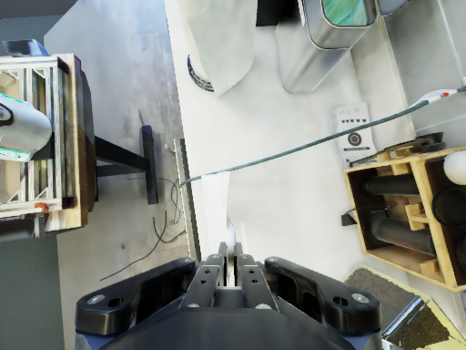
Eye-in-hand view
In the camera picture, the jaws need to travel toward the wooden organizer box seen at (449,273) by going down.
The distance from the camera to the wooden organizer box is 30.2 cm.
Compared with the fingertips, the wooden organizer box sits off to the side by 40.4 cm to the right.
